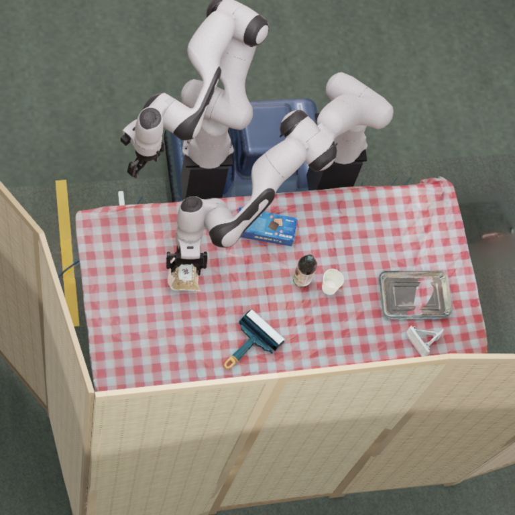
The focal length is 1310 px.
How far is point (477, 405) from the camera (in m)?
3.991
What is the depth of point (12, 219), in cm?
369.2
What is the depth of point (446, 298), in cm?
465.7
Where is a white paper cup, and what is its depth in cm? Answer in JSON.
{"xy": [331, 280], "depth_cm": 463.2}
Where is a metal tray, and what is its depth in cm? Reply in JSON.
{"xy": [393, 300], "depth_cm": 463.6}
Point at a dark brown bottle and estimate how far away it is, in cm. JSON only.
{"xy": [300, 271], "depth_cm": 449.9}
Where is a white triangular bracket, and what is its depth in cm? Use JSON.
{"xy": [422, 351], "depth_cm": 453.3}
